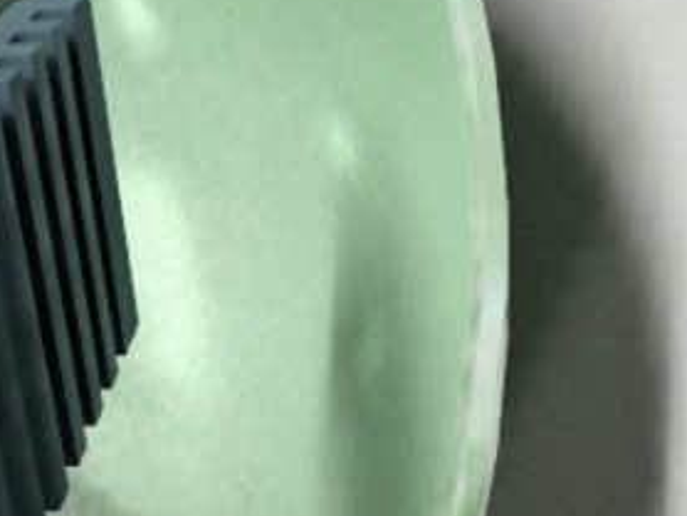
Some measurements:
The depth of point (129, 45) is 16 cm.
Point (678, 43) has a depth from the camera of 14 cm.
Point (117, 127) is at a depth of 16 cm.
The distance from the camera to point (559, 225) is 15 cm.
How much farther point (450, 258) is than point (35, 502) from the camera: 4 cm.
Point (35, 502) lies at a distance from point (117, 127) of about 9 cm.
